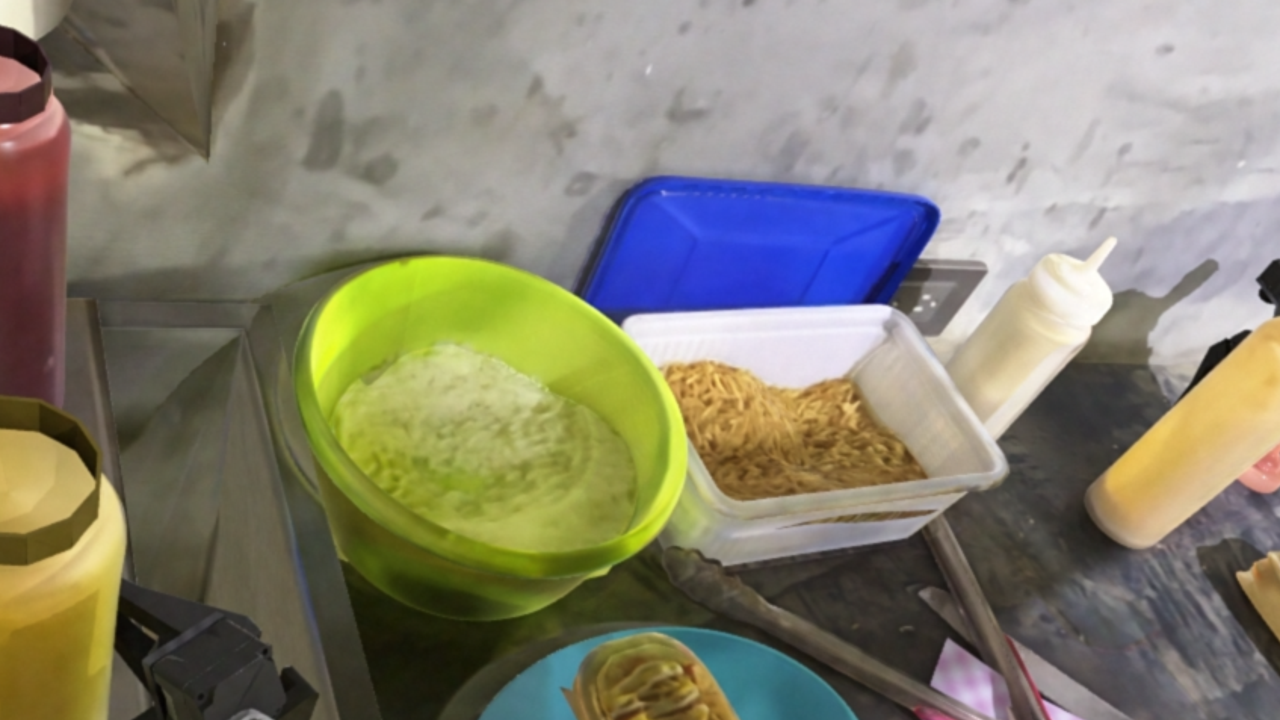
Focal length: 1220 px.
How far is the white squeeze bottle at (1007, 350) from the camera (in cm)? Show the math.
True size ≈ 6.4 cm
Edges: (979, 324), (1045, 386)
Size in the image = √((1045 - 979)² + (386 - 324)²) = 91 px
Depth = focal length · true size / size in the image = 1220 · 6.4 / 91 = 85.8 cm
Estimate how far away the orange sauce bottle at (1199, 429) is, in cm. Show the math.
True size ≈ 7.1 cm
Edges: (1175, 404), (1242, 474)
Size in the image = √((1242 - 1175)² + (474 - 404)²) = 97 px
Depth = focal length · true size / size in the image = 1220 · 7.1 / 97 = 89.3 cm
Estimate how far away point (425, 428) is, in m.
0.811
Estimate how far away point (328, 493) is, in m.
0.699
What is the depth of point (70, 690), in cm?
39.6
